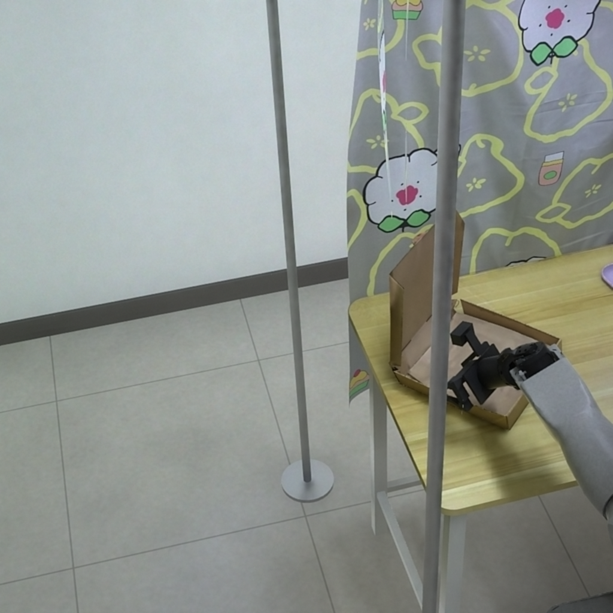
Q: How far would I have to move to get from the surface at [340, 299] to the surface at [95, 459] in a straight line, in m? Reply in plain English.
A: It comes to 0.93 m.
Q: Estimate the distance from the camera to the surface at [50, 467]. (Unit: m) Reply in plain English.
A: Maybe 3.09 m.
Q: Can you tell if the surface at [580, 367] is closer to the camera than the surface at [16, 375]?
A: yep
